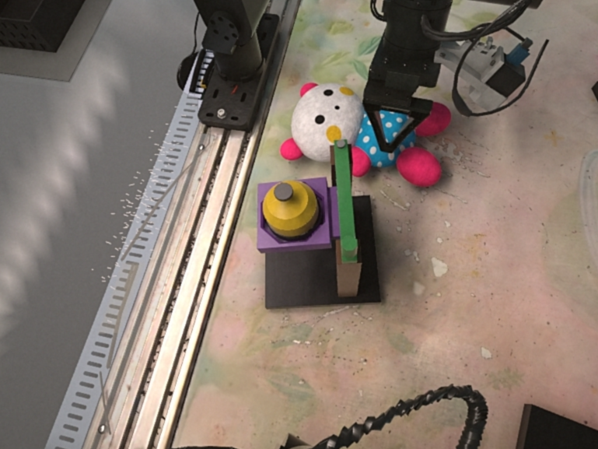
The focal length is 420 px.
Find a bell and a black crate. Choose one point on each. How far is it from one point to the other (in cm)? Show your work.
Bell: pixel (294, 210), depth ≈ 34.9 cm
Black crate: pixel (17, 16), depth ≈ 69.6 cm
Difference in the image plane ≈ 57.4 cm
Depth difference = 69.6 − 34.9 = 34.7 cm
Straight-line distance = √(difference in the image plane² + depth difference²) = √(57.4² + 34.7²) = 67.1 cm
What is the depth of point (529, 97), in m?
0.548
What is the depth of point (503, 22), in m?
0.344
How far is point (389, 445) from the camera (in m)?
0.410
